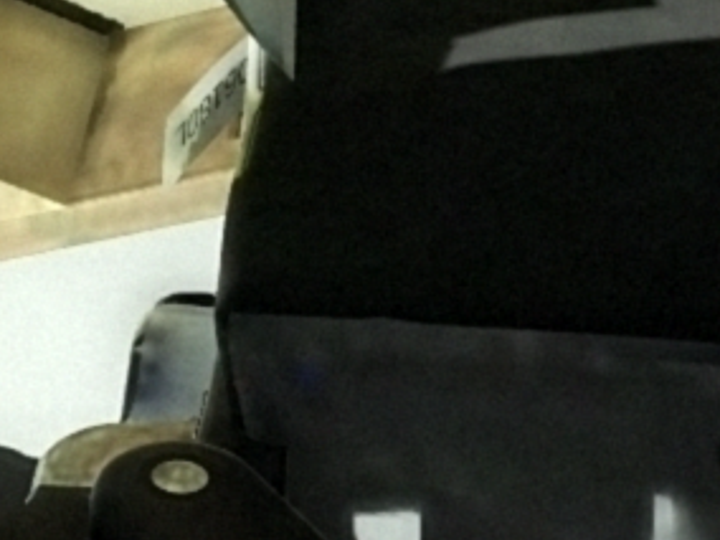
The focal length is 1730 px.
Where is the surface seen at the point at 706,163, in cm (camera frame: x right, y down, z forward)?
(2.5, -0.8, 12.8)

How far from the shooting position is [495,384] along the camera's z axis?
0.123 metres

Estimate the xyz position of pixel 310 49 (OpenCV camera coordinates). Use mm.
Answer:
(-4, -18, 139)

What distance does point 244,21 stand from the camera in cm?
13.5

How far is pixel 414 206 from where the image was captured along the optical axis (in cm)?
12.6

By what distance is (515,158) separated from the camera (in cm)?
12.9

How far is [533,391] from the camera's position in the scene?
0.123 metres

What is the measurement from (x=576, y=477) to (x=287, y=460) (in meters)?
0.022

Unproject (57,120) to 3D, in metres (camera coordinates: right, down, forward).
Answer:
(-0.054, -0.027, 0.309)

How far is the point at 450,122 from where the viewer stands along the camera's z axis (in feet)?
0.430

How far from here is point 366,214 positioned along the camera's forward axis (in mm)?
125

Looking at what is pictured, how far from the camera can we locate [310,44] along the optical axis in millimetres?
140

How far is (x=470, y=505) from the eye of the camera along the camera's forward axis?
5.21 inches

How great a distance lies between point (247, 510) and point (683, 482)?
0.112 feet
